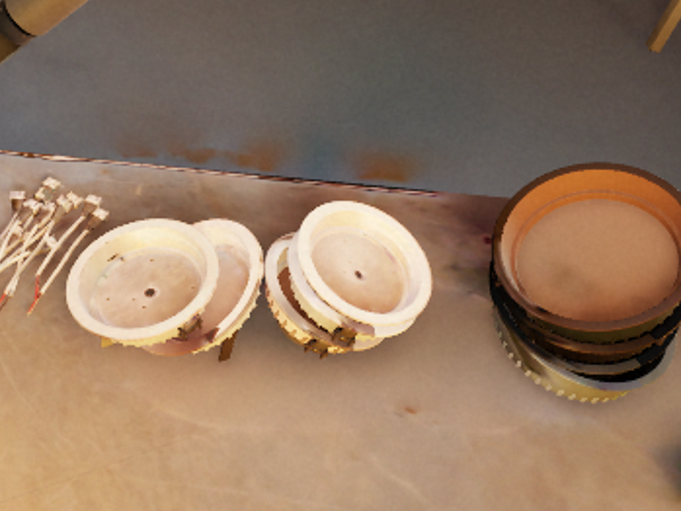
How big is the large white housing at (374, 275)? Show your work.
Real size ≈ 14.5 cm
Edge pixels: (311, 212), (415, 316)
Apparent size = √((415 − 311)² + (316 − 212)²) = 147 px
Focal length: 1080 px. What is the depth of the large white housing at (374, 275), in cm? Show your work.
Depth = focal length × real size / apparent size = 1080 × 14.5 / 147 = 106.5 cm
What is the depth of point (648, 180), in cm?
112.0
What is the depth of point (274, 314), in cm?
106.1
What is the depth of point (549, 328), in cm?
108.1
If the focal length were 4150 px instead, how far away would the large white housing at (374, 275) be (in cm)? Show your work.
Depth = focal length × real size / apparent size = 4150 × 14.5 / 147 = 409.4 cm
